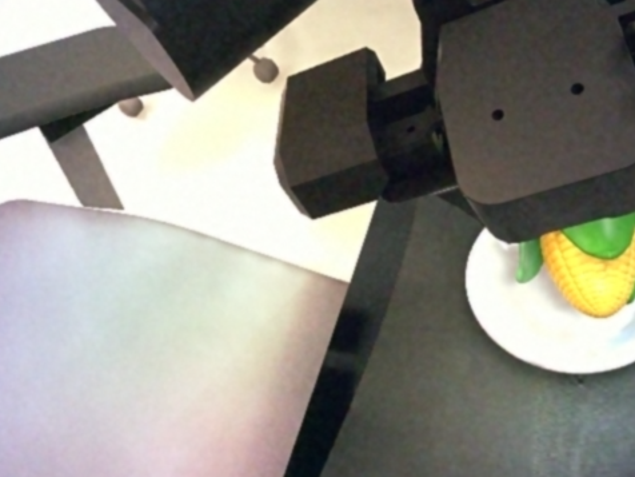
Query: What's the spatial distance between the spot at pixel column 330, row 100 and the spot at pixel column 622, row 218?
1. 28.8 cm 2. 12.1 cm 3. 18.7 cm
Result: 2.
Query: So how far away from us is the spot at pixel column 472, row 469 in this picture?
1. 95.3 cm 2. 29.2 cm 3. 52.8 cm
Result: 2.
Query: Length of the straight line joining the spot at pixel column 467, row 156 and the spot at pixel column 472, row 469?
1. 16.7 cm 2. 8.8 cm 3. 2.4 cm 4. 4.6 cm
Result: 1.
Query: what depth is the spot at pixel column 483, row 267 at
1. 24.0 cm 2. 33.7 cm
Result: 2.
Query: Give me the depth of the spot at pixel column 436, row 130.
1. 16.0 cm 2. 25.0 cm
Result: 2.
